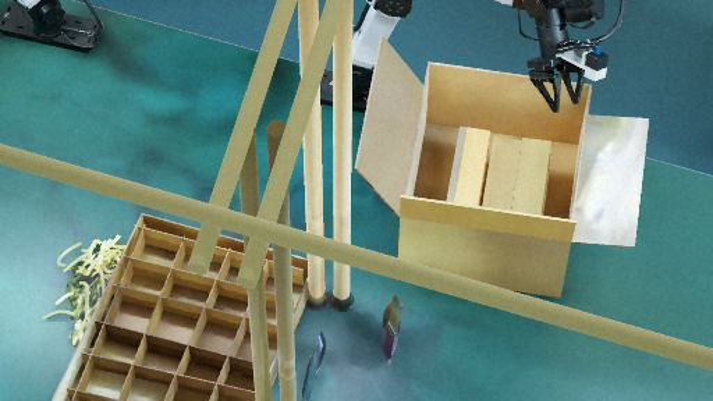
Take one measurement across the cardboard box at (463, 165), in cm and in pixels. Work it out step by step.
Real size ≈ 6.3 cm
Edge pixels: (452, 163), (485, 169)
Apparent size = √((485 - 452)² + (169 - 163)²) = 34 px
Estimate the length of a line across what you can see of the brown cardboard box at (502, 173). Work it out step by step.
Real size ≈ 5.4 cm
Edge pixels: (487, 171), (516, 175)
Apparent size = √((516 - 487)² + (175 - 171)²) = 29 px
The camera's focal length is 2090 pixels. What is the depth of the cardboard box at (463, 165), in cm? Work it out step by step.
Distance from the camera = focal length · real size / apparent size = 2090 · 6.3 / 34 = 387.3 cm
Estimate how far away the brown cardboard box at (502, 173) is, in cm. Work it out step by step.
Distance from the camera = focal length · real size / apparent size = 2090 · 5.4 / 29 = 389.2 cm
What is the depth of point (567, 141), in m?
4.077
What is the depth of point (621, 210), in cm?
375.1
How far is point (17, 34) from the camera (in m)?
4.187
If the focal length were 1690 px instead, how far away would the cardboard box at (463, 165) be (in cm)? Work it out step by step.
Distance from the camera = focal length · real size / apparent size = 1690 · 6.3 / 34 = 313.1 cm
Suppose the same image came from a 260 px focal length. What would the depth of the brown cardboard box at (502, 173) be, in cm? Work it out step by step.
Distance from the camera = focal length · real size / apparent size = 260 · 5.4 / 29 = 48.4 cm
